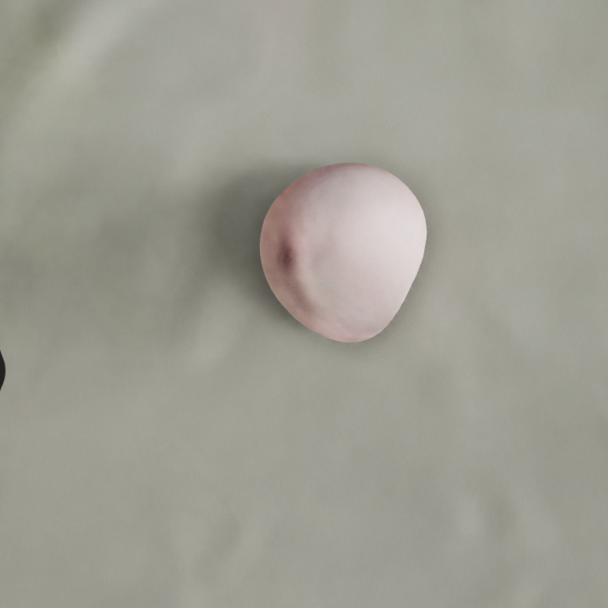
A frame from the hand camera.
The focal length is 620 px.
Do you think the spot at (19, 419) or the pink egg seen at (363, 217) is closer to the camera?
pink egg seen at (363, 217)
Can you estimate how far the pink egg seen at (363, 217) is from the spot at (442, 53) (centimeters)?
10.8
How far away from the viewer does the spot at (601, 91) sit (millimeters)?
263
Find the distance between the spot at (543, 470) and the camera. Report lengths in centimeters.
25.4
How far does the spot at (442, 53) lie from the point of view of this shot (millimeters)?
272
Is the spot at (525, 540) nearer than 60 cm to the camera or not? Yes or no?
Yes.
